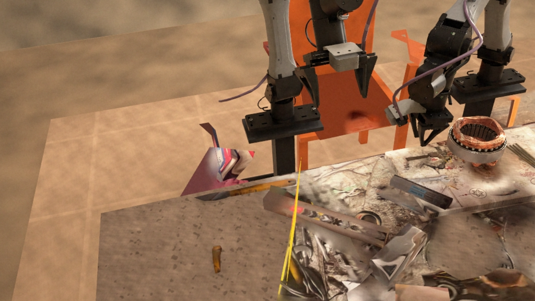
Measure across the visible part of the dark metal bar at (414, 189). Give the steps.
True span ≈ 14.3 cm
Edge pixels: (390, 179), (451, 205)
Apparent span = √((451 - 390)² + (205 - 179)²) = 66 px
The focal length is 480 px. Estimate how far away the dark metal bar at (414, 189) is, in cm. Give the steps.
Depth = focal length × true span / apparent span = 480 × 14.3 / 66 = 104.0 cm
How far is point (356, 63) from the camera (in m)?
0.819
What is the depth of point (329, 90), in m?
2.222
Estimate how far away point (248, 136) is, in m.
1.305
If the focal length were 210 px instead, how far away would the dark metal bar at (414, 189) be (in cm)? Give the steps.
Depth = focal length × true span / apparent span = 210 × 14.3 / 66 = 45.5 cm
